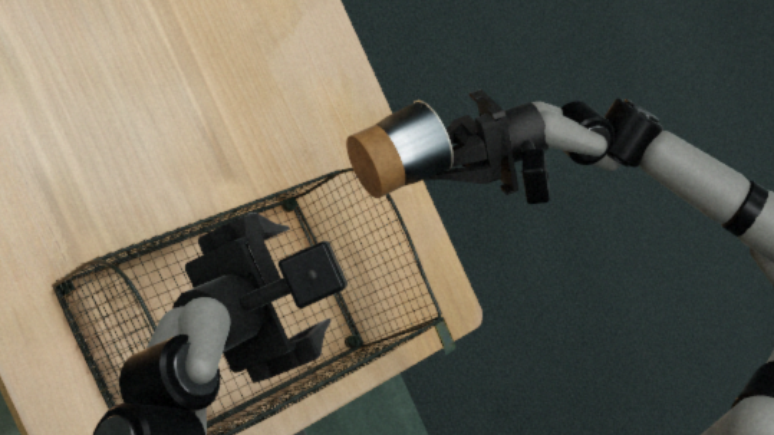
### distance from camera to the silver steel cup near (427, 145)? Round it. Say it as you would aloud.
one hundred ten centimetres

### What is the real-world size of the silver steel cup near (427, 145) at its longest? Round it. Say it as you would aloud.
ten centimetres

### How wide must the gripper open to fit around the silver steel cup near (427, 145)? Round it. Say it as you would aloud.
seven centimetres

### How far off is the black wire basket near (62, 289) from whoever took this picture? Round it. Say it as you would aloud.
one hundred nine centimetres

